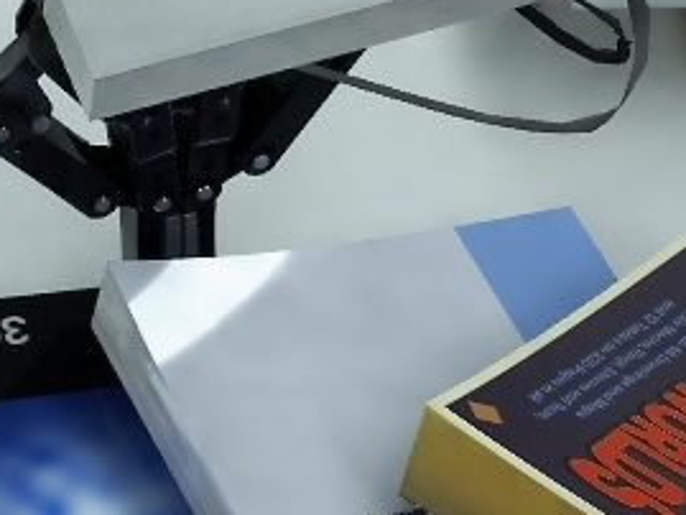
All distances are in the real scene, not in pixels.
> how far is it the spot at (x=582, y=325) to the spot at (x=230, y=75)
Close to 0.14 m.
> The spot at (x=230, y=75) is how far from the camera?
1.69 m, roughly.
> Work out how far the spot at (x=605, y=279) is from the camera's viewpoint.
Somewhere near 1.83 m.
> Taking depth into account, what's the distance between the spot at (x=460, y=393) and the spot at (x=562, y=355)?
Roughly 0.04 m in a straight line.
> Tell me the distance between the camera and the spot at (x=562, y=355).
That's 1.76 m.
